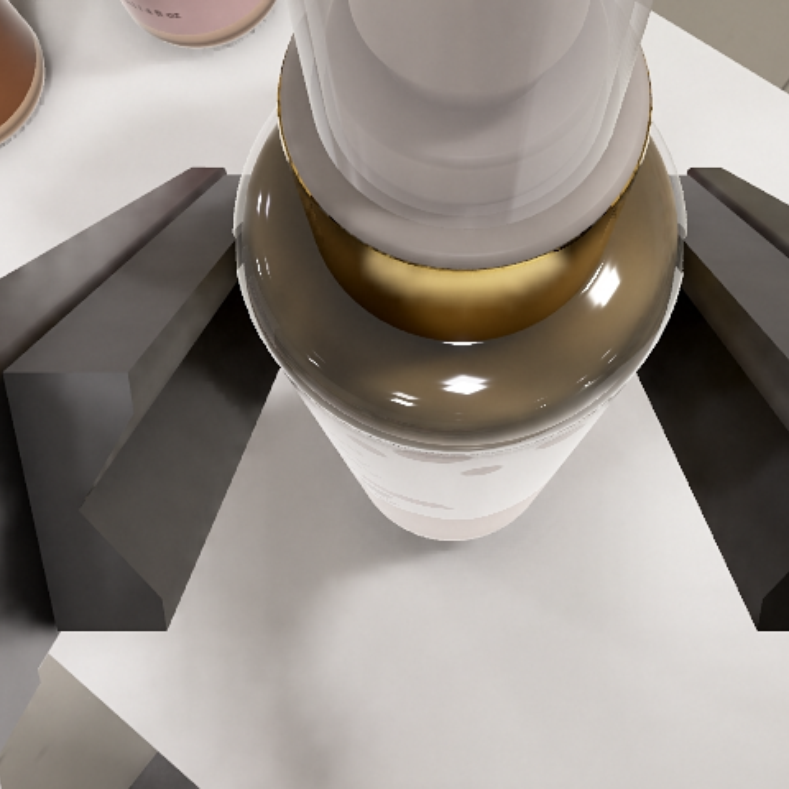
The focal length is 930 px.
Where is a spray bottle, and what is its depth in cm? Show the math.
Position in the image: (341, 278)
Endpoints: (240, 282), (677, 297)
Apparent size = √((677 - 240)² + (297 - 282)²) = 437 px
Actual size ≈ 3.8 cm
Distance = focal length · actual size / apparent size = 930 · 3.8 / 437 = 8.1 cm
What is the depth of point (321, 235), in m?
0.070
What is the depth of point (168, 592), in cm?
6.4
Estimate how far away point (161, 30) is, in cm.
22.0
